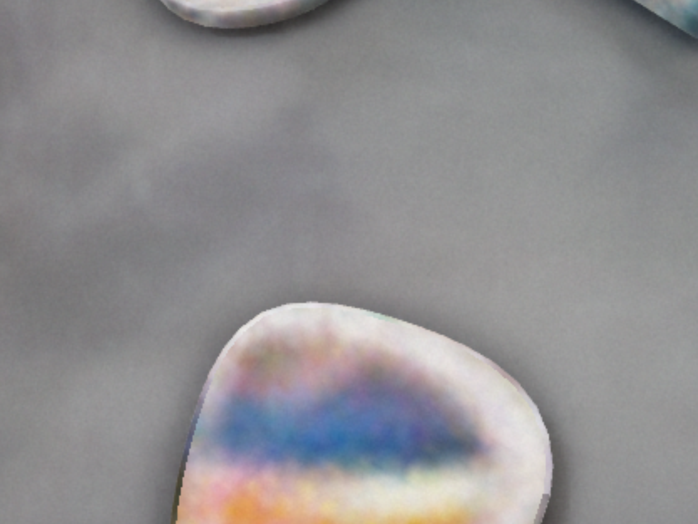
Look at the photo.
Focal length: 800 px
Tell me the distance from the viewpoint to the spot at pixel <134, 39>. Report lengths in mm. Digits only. 189
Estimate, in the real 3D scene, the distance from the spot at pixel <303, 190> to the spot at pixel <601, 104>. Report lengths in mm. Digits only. 68
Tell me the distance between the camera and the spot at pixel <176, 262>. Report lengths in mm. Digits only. 164
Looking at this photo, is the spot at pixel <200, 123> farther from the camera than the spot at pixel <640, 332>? yes
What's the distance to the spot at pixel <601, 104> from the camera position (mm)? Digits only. 171
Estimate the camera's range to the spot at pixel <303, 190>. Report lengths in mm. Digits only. 168
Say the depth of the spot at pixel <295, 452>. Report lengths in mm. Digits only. 140
